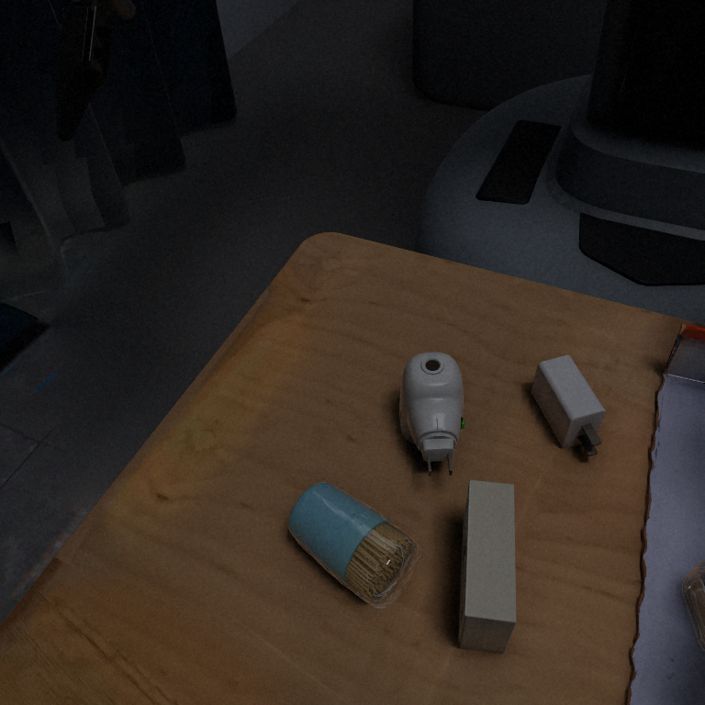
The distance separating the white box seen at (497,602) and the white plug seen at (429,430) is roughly 10.8 cm.
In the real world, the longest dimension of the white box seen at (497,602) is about 8.6 cm.
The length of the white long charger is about 6.5 cm.
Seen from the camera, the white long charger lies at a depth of 38.7 cm.
